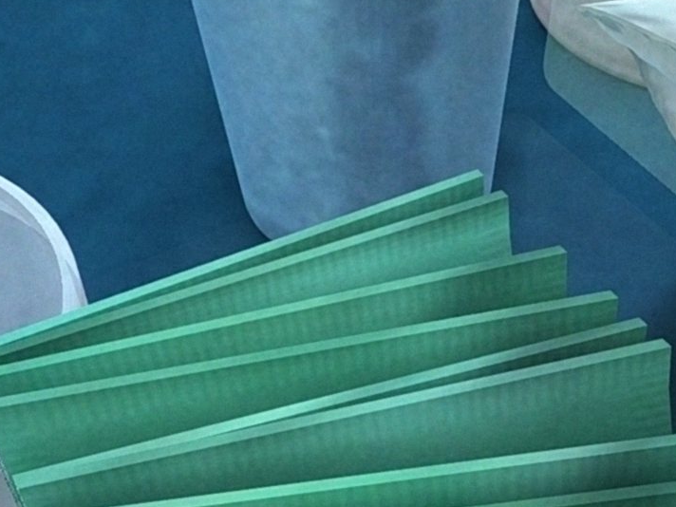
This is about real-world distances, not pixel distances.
[INFO] the spot at (498, 498) / the spot at (318, 247) distance: 4 cm
[INFO] front-most of the spot at (282, 122), the spot at (62, 100): The spot at (282, 122)
[INFO] closer one (the spot at (17, 26), the spot at (537, 443)): The spot at (537, 443)
[INFO] the spot at (498, 498) camera range: 13 cm
[INFO] nearer to lens (the spot at (318, 247) / the spot at (352, 137)): The spot at (318, 247)
